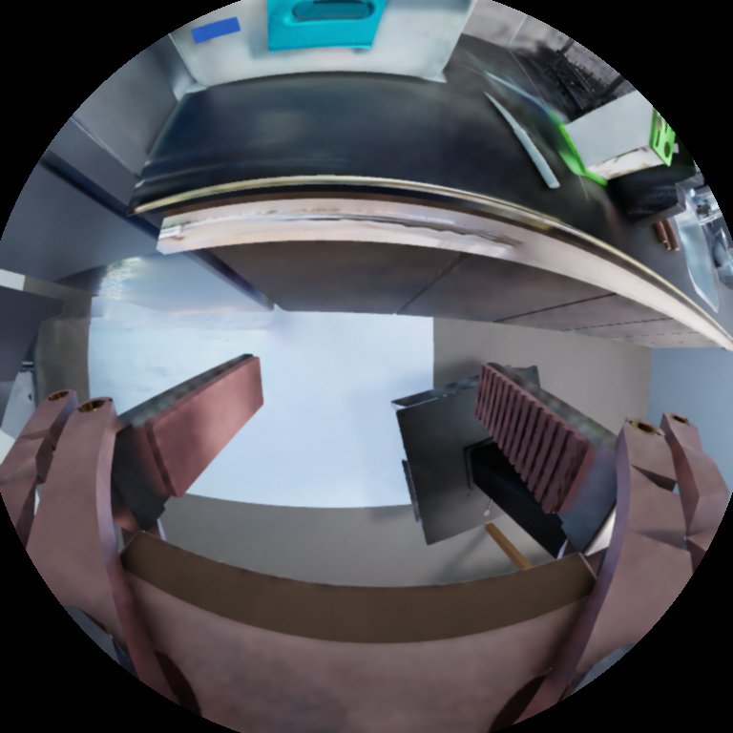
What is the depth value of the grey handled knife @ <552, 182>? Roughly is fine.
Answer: That's 0.22 meters.
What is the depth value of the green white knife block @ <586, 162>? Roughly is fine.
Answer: That's 0.22 meters.
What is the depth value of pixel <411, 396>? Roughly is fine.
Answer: That's 0.99 meters.
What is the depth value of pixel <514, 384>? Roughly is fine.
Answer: That's 0.07 meters.
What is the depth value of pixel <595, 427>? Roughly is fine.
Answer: That's 0.04 meters.
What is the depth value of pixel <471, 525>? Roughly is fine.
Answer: That's 0.86 meters.
